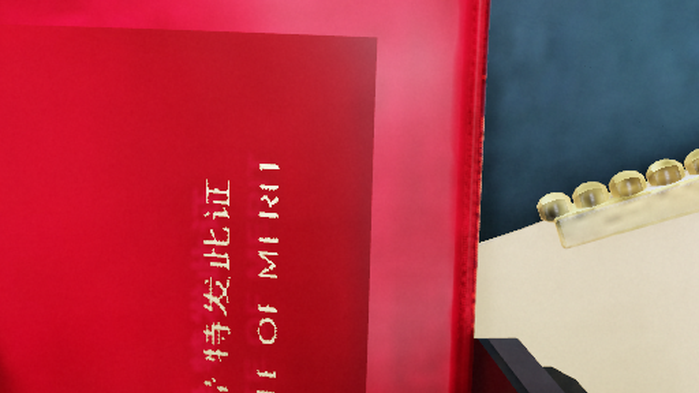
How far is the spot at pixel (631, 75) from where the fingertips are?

About 109 millimeters.

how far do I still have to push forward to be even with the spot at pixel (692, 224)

About 34 millimeters.

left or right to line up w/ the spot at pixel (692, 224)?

Right.

